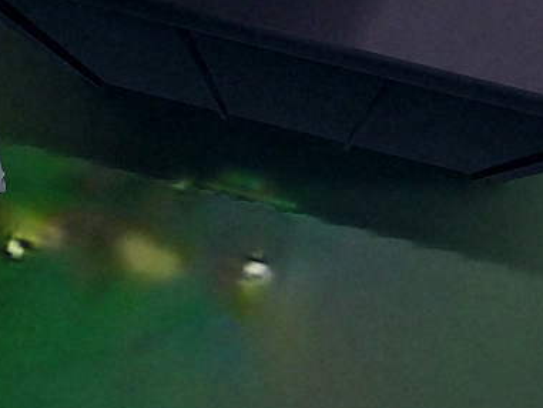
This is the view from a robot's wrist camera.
Point (119, 210) appears at a camera distance of 65 cm.
Point (278, 111) appears at a camera distance of 57 cm.
Point (414, 160) appears at a camera distance of 64 cm.
Point (338, 73) appears at a camera distance of 39 cm.
